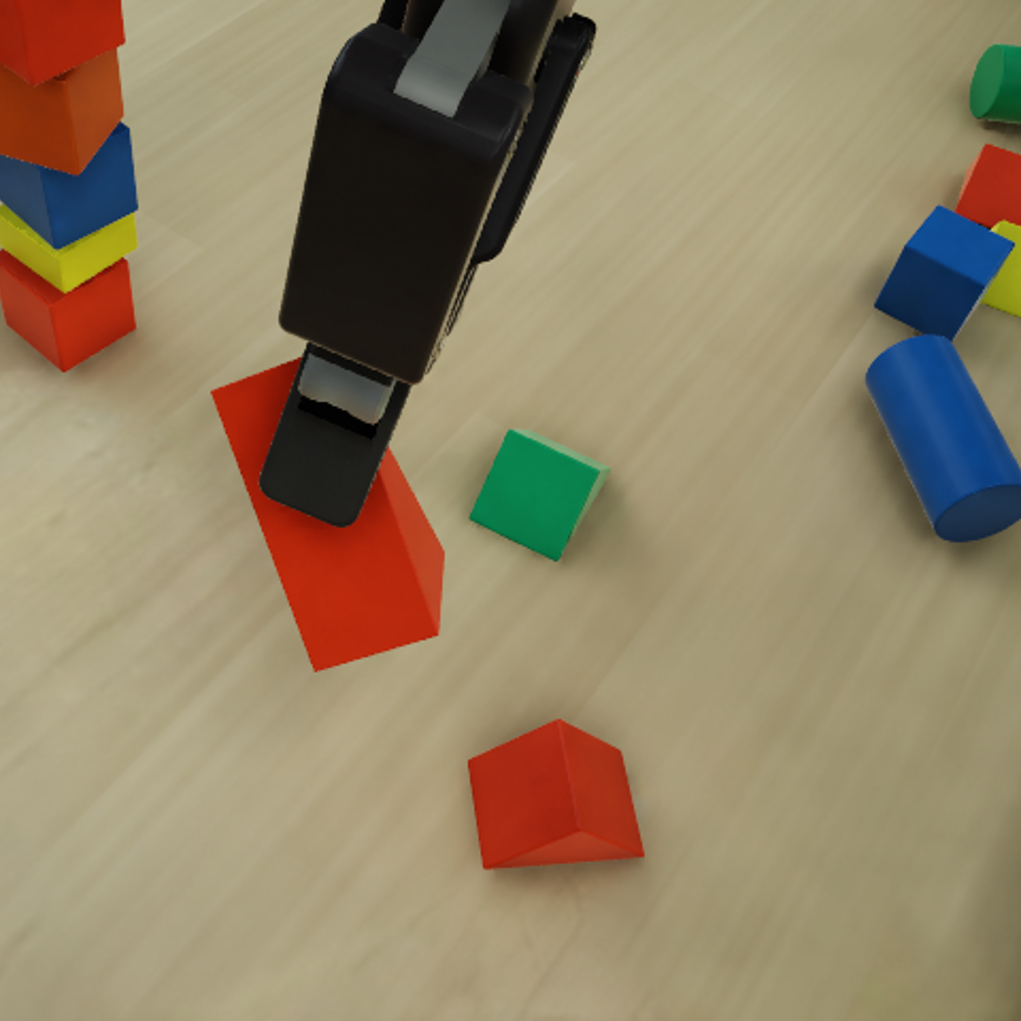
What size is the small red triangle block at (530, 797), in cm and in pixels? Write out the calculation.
True span ≈ 4.1 cm
Edge pixels: (474, 806), (629, 784)
Span in pixels = sqrt((629 - 474)^2 + (806 - 784)^2) = 157 px
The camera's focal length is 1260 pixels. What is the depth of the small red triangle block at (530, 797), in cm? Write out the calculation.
Depth = focal length * true span / span in pixels = 1260 * 4.1 / 157 = 32.9 cm
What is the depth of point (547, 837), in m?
0.298
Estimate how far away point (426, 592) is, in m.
0.263
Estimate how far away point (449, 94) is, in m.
0.175
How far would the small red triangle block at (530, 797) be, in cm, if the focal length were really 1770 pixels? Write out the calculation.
Depth = focal length * true span / span in pixels = 1770 * 4.1 / 157 = 46.2 cm
